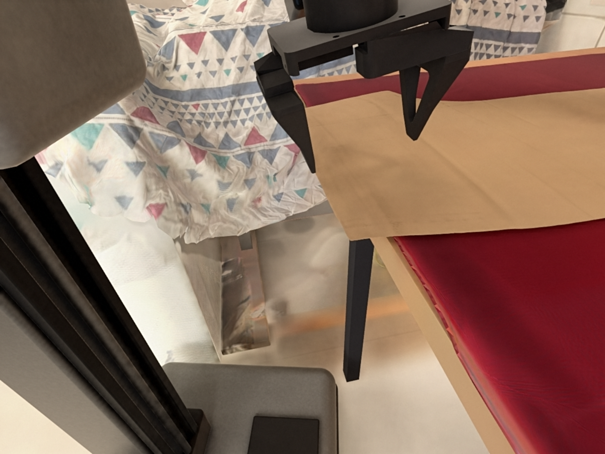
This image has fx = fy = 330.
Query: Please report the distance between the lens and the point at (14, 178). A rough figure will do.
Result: 0.29 m
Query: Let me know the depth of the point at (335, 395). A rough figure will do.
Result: 0.81 m
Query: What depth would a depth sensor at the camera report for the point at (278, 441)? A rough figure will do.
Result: 0.70 m
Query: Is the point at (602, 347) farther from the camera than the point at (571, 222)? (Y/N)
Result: N
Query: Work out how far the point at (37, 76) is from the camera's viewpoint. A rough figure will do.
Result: 0.17 m
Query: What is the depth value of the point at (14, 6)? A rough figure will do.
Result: 0.15 m
